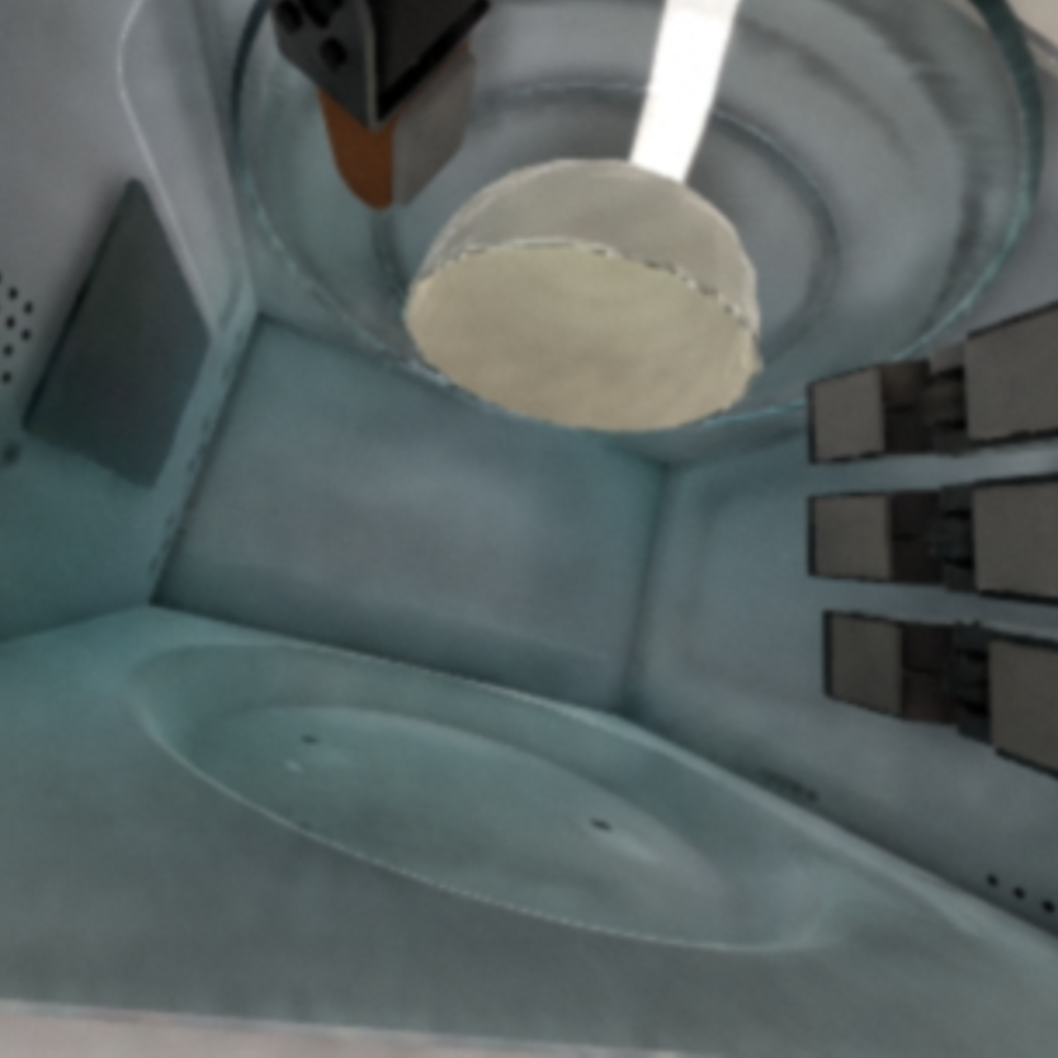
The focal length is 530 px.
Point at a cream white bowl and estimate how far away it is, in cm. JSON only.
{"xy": [535, 324], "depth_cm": 19.8}
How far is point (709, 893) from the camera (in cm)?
15.8
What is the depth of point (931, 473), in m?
0.21
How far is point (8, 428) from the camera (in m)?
0.12
